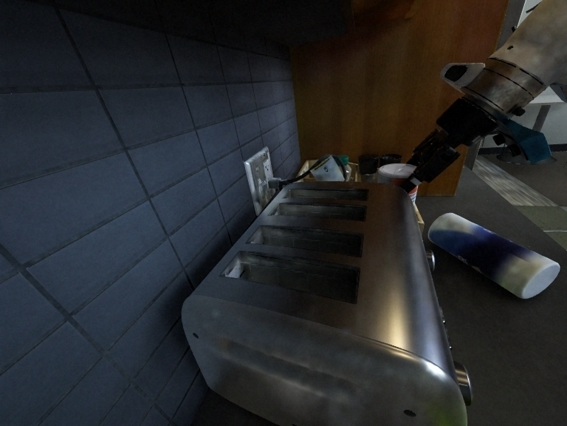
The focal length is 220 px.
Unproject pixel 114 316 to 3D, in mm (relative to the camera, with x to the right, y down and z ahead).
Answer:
(-146, 89, 187)

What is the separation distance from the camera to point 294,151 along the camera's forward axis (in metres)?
0.698

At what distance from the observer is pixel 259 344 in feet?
0.548

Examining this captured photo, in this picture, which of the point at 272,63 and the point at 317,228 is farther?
the point at 272,63

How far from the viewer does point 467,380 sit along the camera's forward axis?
0.624 feet

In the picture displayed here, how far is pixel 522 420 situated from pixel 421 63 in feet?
2.255

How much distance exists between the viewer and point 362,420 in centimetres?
16.1

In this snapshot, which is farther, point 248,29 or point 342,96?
point 342,96

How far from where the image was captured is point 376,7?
40.7cm

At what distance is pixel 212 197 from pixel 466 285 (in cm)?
48.1

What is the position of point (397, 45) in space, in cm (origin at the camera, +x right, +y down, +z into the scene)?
(28.6, -42.0, 54.3)

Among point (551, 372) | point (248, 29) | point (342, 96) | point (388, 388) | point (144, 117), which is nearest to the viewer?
point (388, 388)

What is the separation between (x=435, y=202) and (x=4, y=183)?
83.4cm

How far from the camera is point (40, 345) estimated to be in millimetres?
143

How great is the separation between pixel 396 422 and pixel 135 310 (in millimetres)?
230

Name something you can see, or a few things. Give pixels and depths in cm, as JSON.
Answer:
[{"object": "container", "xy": [367, 162], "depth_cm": 62.7}, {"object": "socket", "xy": [259, 172], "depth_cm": 43.4}, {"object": "silver toaster", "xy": [300, 309], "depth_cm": 16.9}]

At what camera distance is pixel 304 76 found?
63.6cm

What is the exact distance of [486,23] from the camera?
18.96 inches
